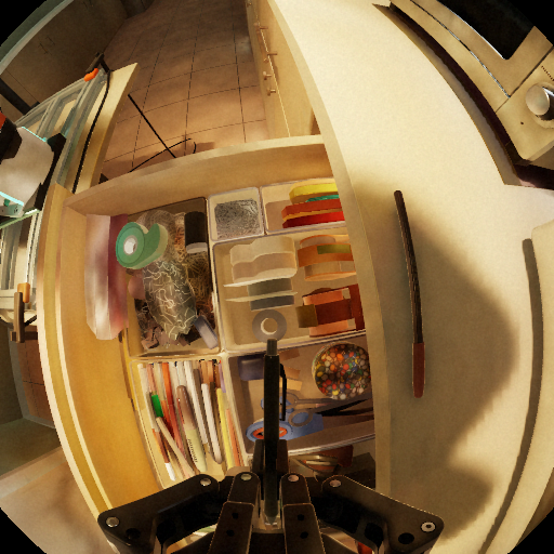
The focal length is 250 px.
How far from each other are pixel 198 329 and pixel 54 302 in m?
0.211

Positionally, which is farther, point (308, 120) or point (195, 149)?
point (195, 149)

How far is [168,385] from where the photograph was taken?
0.995ft

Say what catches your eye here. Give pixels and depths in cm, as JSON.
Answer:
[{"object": "black pen", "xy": [272, 429], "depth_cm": 12.5}]

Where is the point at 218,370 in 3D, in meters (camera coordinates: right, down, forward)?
(-0.082, 0.130, 0.323)

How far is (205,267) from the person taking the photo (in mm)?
343

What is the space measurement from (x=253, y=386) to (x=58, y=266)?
0.331 m

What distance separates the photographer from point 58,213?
253 mm

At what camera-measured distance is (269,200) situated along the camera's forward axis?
0.384m

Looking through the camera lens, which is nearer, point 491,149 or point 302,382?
point 491,149

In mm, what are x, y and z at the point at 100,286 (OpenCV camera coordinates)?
(-264, 14, 306)

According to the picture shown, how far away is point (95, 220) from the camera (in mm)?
305

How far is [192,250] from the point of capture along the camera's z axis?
1.090ft

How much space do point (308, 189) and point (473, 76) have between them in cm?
28.2

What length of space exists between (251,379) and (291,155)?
297 mm

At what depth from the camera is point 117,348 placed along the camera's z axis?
1.146 ft

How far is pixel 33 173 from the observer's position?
267mm

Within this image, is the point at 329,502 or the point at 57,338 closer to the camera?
the point at 329,502
